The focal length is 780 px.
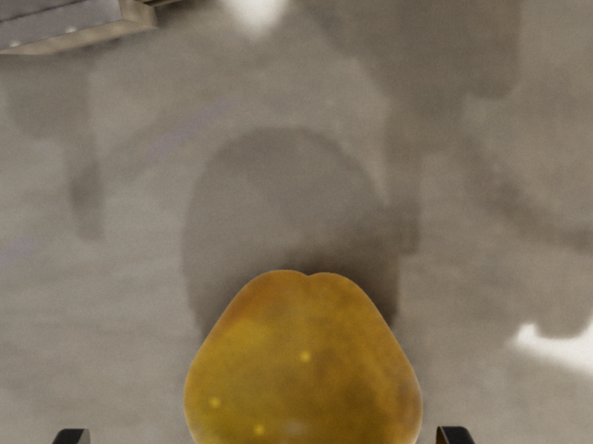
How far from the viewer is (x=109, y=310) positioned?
226 millimetres

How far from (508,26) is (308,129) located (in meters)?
0.06

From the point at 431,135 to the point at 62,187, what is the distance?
0.10m

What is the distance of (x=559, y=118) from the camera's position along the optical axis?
21.7cm

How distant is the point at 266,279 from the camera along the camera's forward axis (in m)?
0.20

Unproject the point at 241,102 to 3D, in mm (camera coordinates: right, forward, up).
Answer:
(-15, 214, 33)

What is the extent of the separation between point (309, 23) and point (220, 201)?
0.06 metres

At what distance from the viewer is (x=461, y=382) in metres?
0.23

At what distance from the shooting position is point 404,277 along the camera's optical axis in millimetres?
225

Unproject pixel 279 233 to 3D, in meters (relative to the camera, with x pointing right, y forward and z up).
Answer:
(-0.005, 0.222, -0.003)

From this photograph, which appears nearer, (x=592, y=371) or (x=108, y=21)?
(x=108, y=21)

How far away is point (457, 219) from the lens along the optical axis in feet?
0.73

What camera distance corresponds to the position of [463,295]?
0.23 meters

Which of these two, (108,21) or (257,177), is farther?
(257,177)

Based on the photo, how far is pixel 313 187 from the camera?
0.720 feet

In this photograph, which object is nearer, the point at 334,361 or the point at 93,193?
the point at 334,361

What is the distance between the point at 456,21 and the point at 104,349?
136 mm
